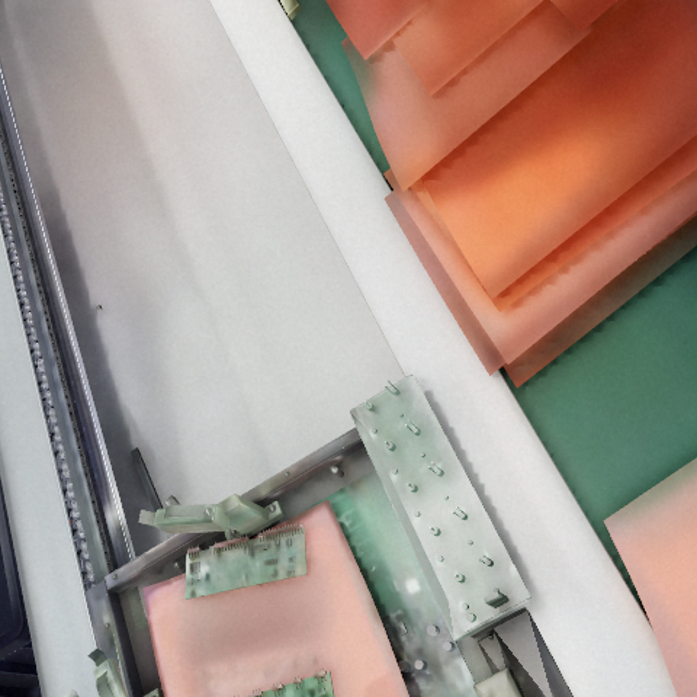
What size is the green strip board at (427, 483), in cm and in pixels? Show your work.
Actual size ~ 16.2 cm
Edges: (381, 395), (497, 615)
Size in the image = sqrt((497 - 381)**2 + (615 - 395)**2) = 249 px
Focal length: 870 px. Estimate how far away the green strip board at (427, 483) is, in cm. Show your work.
Depth = focal length * actual size / size in the image = 870 * 16.2 / 249 = 56.6 cm
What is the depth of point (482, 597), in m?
0.516
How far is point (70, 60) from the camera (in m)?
1.142
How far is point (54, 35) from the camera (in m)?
1.180
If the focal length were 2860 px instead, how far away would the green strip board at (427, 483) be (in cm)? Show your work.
Depth = focal length * actual size / size in the image = 2860 * 16.2 / 249 = 186.1 cm
